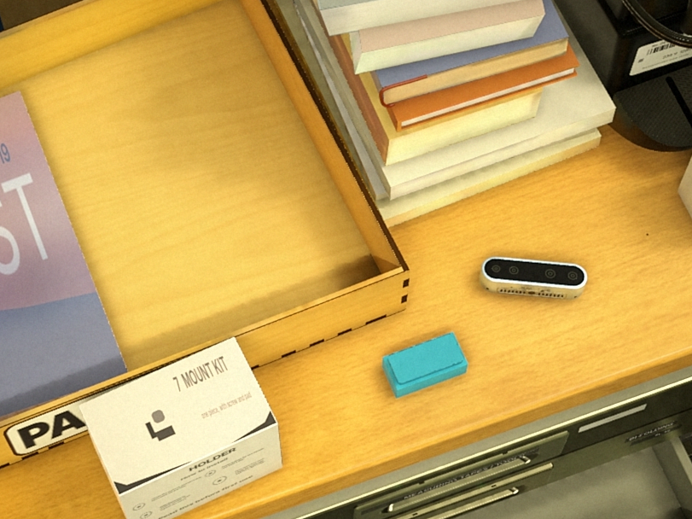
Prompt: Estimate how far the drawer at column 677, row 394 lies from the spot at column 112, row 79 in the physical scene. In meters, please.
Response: My estimate is 0.59 meters.

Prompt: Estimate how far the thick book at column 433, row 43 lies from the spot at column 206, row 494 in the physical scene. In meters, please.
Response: My estimate is 0.40 meters.

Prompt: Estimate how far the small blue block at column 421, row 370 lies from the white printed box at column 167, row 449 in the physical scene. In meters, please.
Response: My estimate is 0.23 meters.

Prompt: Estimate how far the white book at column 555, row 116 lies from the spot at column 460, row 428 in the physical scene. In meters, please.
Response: My estimate is 0.29 meters.

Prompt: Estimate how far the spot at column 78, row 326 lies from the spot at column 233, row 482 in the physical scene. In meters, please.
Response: My estimate is 0.19 meters.

